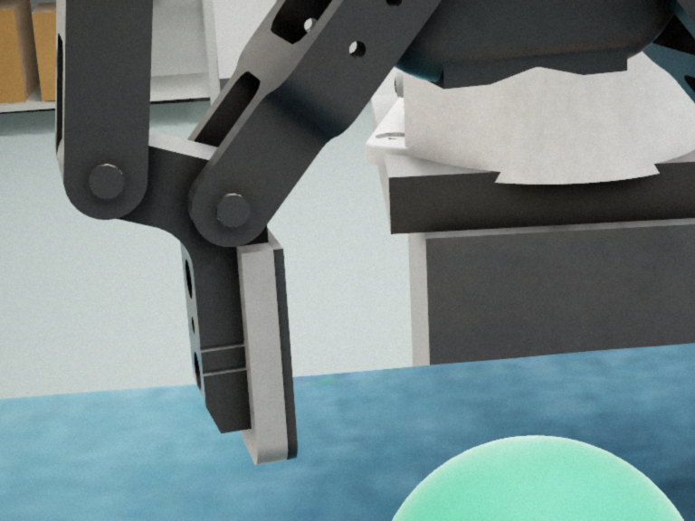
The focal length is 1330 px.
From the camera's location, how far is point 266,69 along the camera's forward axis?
0.20 metres

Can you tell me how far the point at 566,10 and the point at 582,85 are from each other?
391mm

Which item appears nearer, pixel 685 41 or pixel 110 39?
pixel 110 39

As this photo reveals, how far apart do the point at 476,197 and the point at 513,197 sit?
1.7cm

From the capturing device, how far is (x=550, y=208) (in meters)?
0.60

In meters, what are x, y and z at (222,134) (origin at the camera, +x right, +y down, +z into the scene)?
(-0.020, -0.020, 0.216)

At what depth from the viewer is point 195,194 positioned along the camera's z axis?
19.8cm

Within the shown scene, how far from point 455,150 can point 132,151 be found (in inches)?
16.93

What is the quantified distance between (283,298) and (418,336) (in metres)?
0.49

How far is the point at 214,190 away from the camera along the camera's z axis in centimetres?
19.8

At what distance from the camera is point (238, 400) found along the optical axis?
0.703 ft

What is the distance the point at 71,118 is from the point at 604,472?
0.11 m

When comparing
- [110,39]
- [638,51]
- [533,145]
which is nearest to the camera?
[110,39]

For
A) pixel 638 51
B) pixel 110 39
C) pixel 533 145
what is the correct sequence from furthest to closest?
1. pixel 533 145
2. pixel 638 51
3. pixel 110 39

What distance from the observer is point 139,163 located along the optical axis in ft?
0.64

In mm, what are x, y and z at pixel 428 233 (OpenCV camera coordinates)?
(37, -12, 605)

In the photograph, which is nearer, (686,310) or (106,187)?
(106,187)

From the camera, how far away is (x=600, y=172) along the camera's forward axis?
592 millimetres

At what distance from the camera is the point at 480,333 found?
24.11 inches

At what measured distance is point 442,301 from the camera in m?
0.61

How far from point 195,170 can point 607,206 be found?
42.8 centimetres

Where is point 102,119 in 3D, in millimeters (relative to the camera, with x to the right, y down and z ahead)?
(-35, -20, 191)

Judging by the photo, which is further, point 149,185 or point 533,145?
point 533,145
